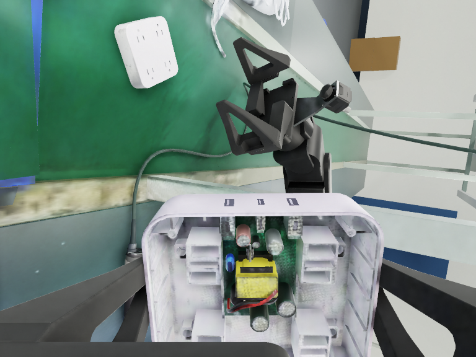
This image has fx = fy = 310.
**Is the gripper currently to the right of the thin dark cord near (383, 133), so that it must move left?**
no

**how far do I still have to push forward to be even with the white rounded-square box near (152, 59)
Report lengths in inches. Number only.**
15.6

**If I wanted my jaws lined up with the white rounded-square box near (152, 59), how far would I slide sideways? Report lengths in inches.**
5.7 to the left

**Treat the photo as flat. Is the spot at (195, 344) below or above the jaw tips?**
below

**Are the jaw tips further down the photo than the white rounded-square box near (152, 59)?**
yes

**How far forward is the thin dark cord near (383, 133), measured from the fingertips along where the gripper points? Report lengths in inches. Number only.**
14.3

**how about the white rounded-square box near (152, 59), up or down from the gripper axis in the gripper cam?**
up

